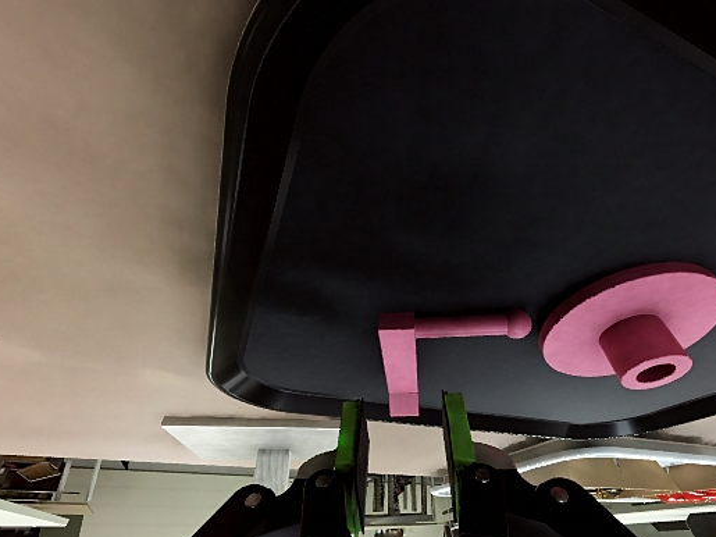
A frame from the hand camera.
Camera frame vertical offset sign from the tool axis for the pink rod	up
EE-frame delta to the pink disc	right 3.5 in, up 1.6 in, forward 0.6 in
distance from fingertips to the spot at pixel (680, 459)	14.0 in
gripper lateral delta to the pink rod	left 0.1 in
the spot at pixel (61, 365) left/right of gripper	left
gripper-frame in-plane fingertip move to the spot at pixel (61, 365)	left 7.8 in, down 0.4 in
